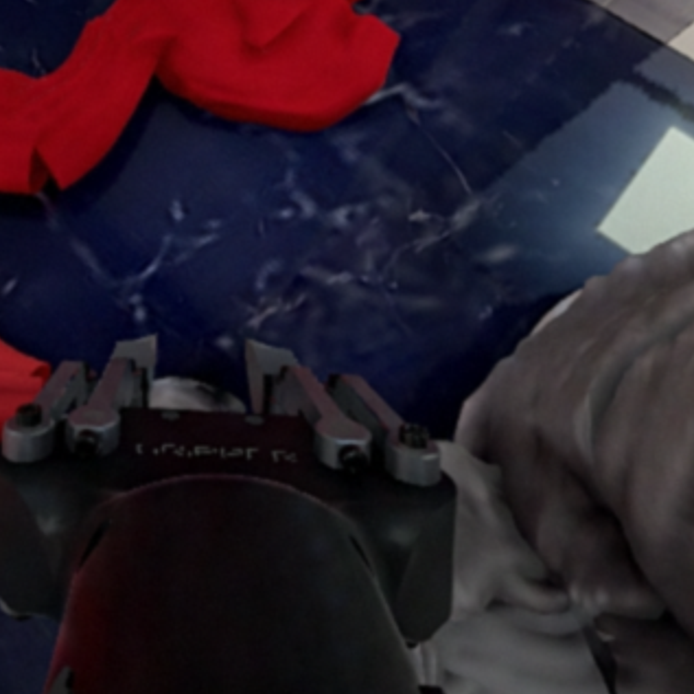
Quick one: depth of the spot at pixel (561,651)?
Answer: In this image, the depth of the spot at pixel (561,651) is roughly 0.212 m.
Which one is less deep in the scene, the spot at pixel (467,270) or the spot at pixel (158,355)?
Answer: The nearer to the camera, of the spot at pixel (467,270) and the spot at pixel (158,355), is the spot at pixel (158,355).
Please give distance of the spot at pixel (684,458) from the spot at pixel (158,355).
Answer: Between the spot at pixel (684,458) and the spot at pixel (158,355), the distance is 0.160 m.
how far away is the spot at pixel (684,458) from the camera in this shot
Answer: Seen from the camera, the spot at pixel (684,458) lies at a depth of 0.177 m.
